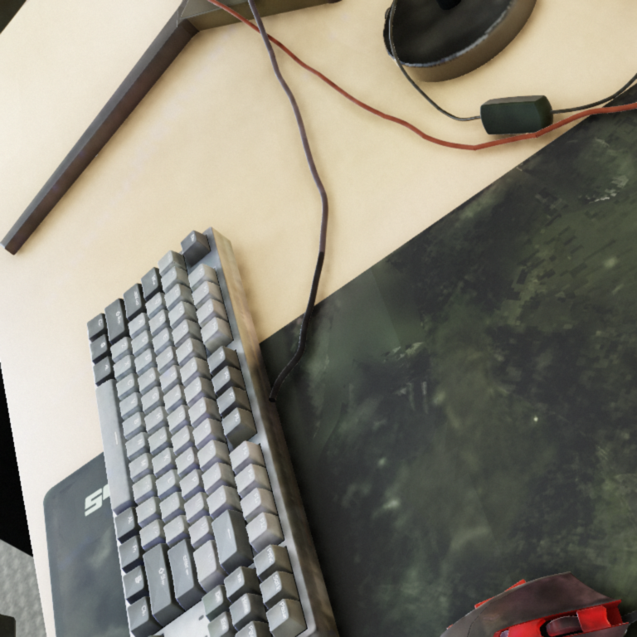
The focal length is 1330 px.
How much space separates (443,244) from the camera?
86.6 centimetres

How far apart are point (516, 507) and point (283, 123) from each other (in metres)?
0.432

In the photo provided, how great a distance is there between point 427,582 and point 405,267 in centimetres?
22.8

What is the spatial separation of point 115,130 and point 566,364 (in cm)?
57.0

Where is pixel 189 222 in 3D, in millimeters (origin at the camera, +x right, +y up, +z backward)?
(-102, 76, -1051)

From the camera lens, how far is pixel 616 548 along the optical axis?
2.224 ft

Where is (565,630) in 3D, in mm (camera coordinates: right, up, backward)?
(118, -150, -638)

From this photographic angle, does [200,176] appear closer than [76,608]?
No

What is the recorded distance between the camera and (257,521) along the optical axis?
2.557 ft

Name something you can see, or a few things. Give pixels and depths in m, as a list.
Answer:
- red cable (522,137): 0.866 m
- dark cable (274,65): 1.078 m

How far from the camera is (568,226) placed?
811mm

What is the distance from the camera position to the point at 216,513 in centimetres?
80.9

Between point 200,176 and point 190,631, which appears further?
point 200,176

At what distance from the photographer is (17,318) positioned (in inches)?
44.30

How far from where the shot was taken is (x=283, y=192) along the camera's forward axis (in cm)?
100.0

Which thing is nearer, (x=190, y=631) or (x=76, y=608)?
(x=190, y=631)

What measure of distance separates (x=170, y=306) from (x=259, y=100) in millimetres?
224

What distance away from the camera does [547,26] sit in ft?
3.024
